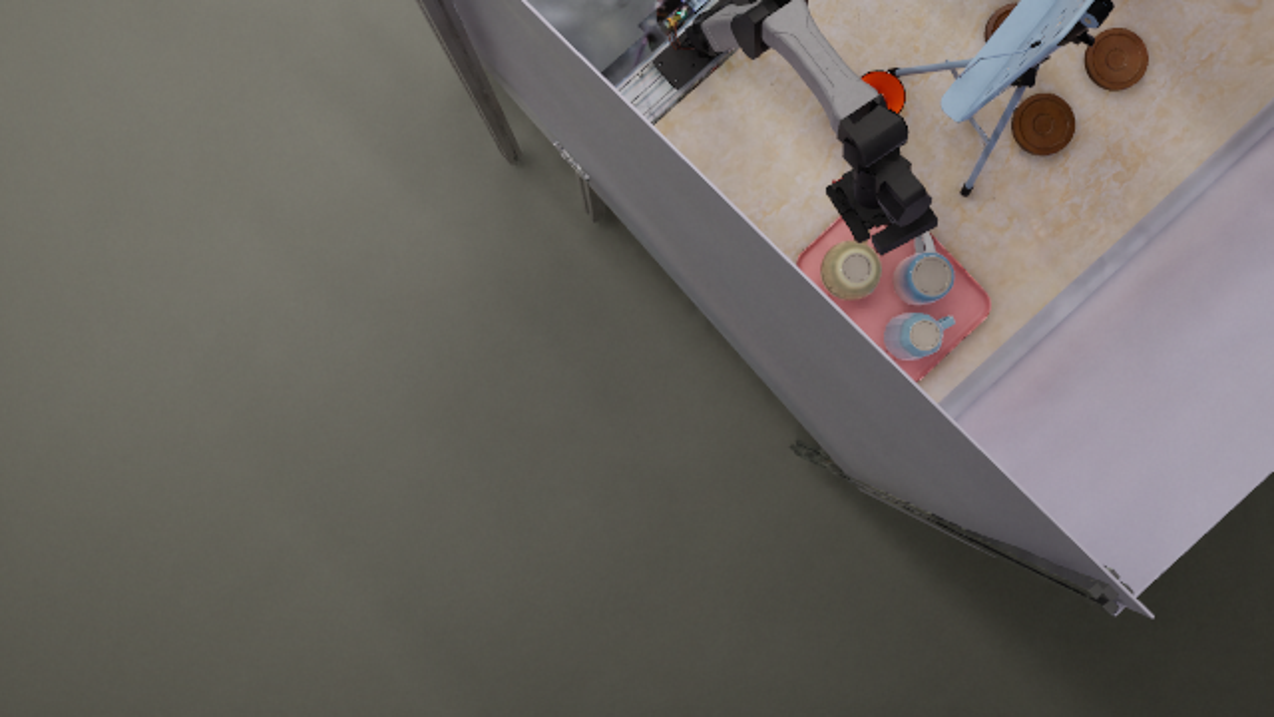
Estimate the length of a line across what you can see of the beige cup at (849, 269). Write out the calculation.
True size ≈ 10.3 cm
Opposite edges: (820, 269), (881, 269)
Size in the image = 881 − 820 = 61 px
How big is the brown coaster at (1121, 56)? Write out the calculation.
True size ≈ 11.3 cm
Opposite edges: (1116, 27), (1116, 91)
Size in the image = 91 − 27 = 64 px
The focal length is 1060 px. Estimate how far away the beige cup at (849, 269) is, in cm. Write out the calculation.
Distance from the camera = focal length × true size ÷ size in the image = 1060 × 10.3 ÷ 61 = 179.0 cm
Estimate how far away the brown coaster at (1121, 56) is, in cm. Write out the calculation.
Distance from the camera = focal length × true size ÷ size in the image = 1060 × 11.3 ÷ 64 = 187.2 cm
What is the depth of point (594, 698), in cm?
263.0
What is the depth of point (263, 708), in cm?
261.5
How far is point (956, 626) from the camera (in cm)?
264.8
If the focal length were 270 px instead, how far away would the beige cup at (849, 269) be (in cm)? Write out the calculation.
Distance from the camera = focal length × true size ÷ size in the image = 270 × 10.3 ÷ 61 = 45.6 cm
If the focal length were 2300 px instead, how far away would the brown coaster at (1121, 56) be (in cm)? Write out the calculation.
Distance from the camera = focal length × true size ÷ size in the image = 2300 × 11.3 ÷ 64 = 406.1 cm
